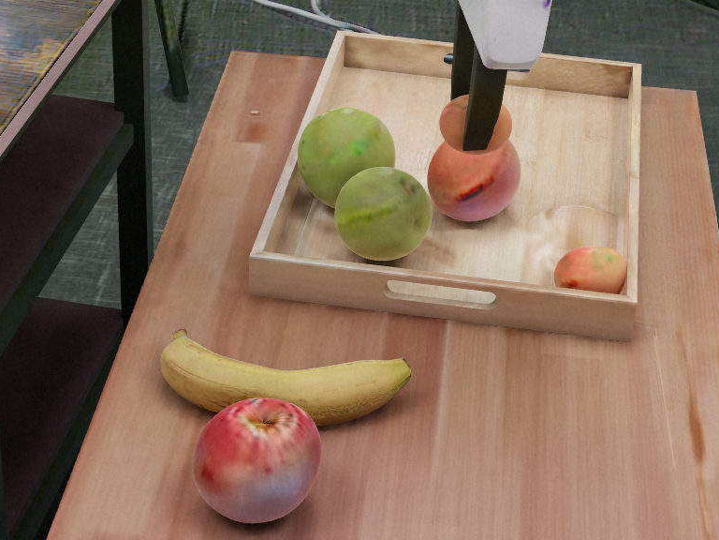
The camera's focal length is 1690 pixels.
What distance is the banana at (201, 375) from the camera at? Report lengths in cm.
114 cm
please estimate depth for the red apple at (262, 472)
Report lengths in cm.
102 cm
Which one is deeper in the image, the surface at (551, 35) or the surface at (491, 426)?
The surface at (551, 35)
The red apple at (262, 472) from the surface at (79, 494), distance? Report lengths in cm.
14 cm
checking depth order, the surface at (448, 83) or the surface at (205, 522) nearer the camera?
The surface at (205, 522)
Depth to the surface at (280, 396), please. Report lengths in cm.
113 cm
